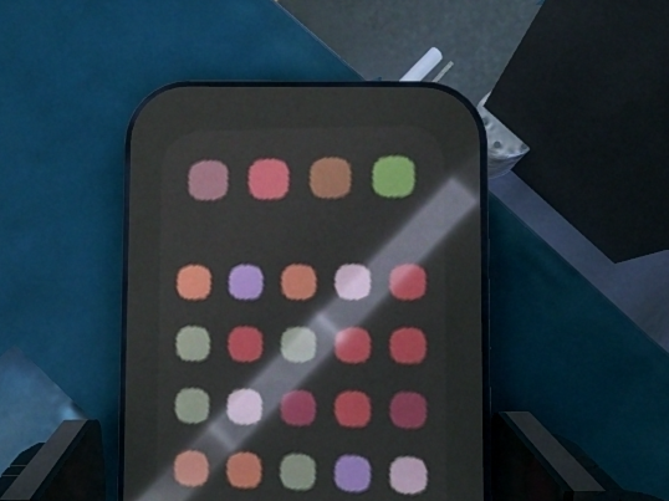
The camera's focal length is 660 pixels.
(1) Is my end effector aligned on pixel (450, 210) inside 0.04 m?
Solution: No
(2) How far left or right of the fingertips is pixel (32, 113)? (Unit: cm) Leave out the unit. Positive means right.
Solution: -6.6
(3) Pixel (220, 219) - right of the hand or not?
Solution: No
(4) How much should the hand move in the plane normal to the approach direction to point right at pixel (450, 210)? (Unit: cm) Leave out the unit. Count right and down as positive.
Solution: 3.4, -5.3
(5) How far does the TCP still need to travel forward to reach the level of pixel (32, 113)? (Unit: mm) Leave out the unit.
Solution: 32
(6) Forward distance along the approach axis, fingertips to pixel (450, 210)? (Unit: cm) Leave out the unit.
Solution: 0.5
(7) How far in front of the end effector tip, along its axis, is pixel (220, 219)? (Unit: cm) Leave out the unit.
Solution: 1.0
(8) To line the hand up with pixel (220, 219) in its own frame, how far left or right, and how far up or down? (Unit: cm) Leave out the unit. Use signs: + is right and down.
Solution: -1.7, -5.1
